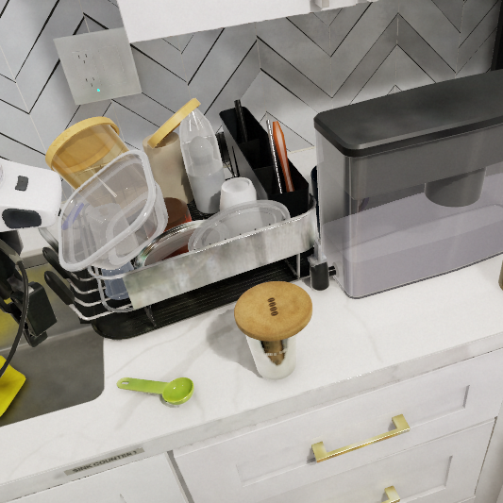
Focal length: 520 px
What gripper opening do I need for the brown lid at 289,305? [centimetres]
About 9.6cm across.
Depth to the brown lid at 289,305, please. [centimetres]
It's about 63.8cm away.
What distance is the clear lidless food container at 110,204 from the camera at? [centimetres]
69.9cm or so.
